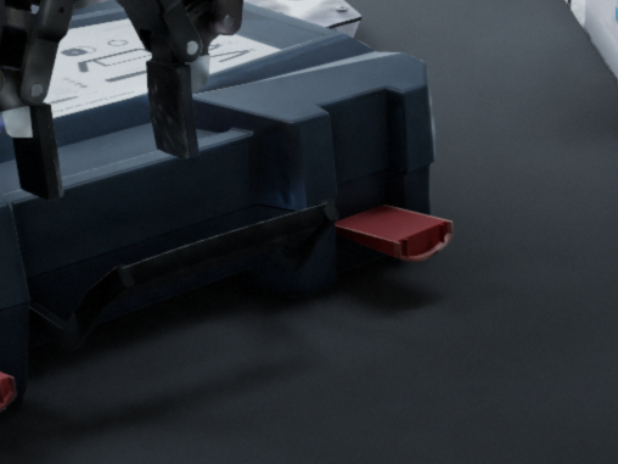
closest to lens, the spot at x=228, y=456 or the spot at x=417, y=329 = The spot at x=228, y=456.
the spot at x=28, y=9 camera distance = 0.657 m.
lens-to-spot at x=595, y=42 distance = 1.274 m.
the spot at x=355, y=18 range from camera = 1.170 m.
the spot at x=529, y=219 camera distance = 0.907 m.
camera-to-spot at x=607, y=322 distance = 0.796 m.
